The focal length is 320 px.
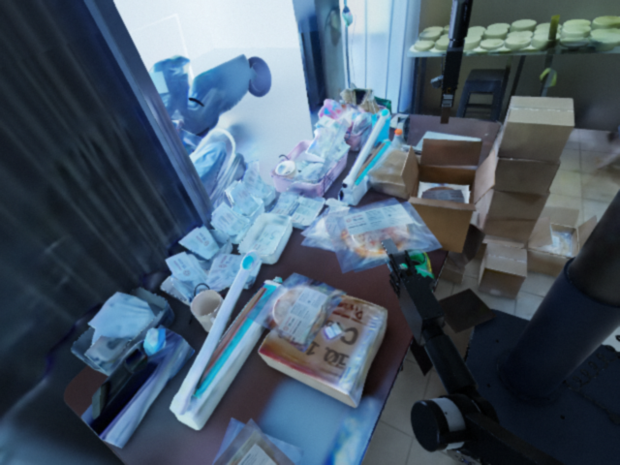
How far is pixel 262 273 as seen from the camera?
3.530 feet

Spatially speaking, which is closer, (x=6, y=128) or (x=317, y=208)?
(x=6, y=128)

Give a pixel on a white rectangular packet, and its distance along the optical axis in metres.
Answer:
(218, 264), 1.071 metres

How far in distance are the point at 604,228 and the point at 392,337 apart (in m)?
0.518

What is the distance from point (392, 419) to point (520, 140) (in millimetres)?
1296

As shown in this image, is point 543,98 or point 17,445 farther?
point 543,98

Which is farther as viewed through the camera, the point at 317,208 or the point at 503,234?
the point at 503,234

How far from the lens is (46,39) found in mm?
704

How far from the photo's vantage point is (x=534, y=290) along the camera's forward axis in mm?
1682

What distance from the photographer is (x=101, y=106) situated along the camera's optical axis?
829mm

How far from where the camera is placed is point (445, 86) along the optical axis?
0.892m

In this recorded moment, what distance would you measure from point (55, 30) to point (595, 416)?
1.855 metres

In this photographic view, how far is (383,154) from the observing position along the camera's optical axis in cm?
136.8

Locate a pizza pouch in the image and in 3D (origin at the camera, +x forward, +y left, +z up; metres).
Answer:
(347, 237), at (0.748, -0.087, -0.012)

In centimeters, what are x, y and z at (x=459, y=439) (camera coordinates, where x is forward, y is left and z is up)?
(39.6, -18.6, -25.6)

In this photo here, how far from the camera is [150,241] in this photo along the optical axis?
3.473 ft

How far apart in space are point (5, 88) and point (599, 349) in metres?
1.925

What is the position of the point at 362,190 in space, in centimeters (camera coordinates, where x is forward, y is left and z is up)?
(127.7, -21.1, 16.9)

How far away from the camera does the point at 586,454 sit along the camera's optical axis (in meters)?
0.972

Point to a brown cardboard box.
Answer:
[455,154]
